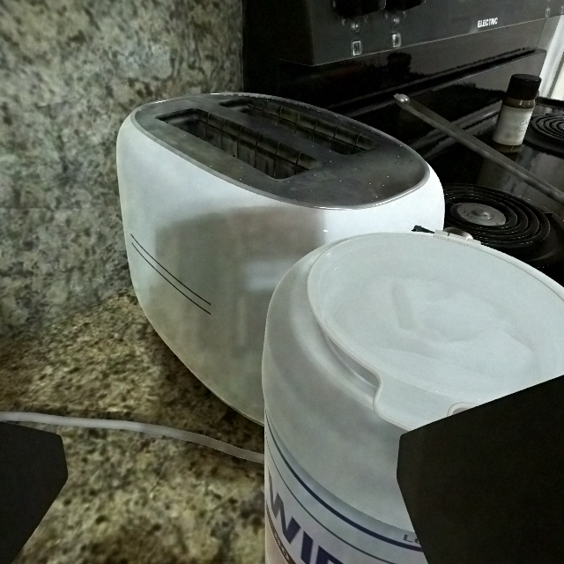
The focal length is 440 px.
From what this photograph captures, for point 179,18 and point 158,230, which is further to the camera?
point 179,18

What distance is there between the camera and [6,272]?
0.380m

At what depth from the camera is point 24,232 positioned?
37.6 cm

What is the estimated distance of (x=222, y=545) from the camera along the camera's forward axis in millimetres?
275

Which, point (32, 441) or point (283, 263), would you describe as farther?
point (283, 263)

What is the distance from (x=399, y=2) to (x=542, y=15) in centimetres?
46.9

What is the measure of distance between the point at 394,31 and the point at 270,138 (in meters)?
0.275

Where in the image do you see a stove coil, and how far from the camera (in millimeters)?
(478, 215), 488 millimeters

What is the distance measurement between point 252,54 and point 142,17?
0.116 metres

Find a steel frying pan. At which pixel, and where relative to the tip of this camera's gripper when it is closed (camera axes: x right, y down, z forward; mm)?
(468, 140), offset (212, -191, 375)

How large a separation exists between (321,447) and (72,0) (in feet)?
1.217

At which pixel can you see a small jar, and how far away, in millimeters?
[508,137], 661 millimeters

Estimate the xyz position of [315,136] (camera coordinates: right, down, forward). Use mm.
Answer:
(26, -115, 346)

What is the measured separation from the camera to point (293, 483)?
0.450 feet

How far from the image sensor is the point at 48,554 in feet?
0.884

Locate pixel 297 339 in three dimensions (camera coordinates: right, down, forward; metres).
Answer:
(0.004, 0.016, 0.122)

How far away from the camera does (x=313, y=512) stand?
5.28 inches

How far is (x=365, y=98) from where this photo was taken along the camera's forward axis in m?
0.550

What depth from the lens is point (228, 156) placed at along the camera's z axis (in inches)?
10.75

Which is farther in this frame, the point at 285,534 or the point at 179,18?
the point at 179,18
